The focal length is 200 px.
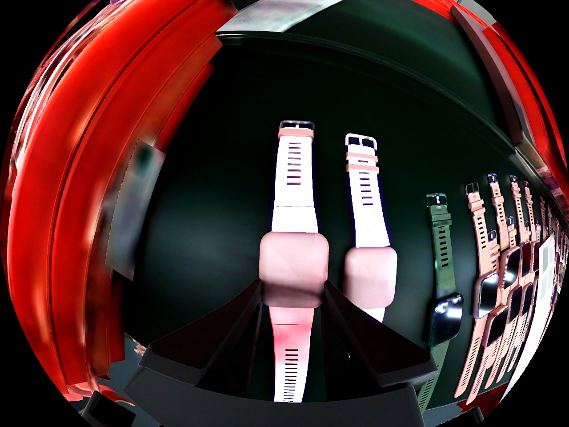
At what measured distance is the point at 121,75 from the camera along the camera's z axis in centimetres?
6.0

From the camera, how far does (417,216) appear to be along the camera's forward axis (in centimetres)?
13.0

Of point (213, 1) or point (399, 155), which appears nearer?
point (213, 1)

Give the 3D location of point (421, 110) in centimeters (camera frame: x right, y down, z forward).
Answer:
(13.5, -10.1, 14.4)

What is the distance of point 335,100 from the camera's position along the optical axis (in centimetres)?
14.7

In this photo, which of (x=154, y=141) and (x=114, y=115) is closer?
(x=114, y=115)

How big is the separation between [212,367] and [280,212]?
82 millimetres

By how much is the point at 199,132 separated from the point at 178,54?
73 millimetres

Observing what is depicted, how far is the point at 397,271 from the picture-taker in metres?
0.125

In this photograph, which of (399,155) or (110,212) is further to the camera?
(399,155)

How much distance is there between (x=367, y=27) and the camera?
0.166 m

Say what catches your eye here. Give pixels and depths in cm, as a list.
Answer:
- pink watch (292, 305): 9.9 cm
- green watch (450, 309): 10.6 cm

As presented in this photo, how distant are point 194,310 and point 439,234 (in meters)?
0.202

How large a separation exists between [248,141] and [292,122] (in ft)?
0.121

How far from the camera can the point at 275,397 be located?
10.5cm

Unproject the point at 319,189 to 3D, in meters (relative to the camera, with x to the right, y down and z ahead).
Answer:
(0.024, -0.017, 0.136)

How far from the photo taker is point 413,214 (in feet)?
0.429

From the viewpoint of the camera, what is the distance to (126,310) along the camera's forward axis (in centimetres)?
12.8
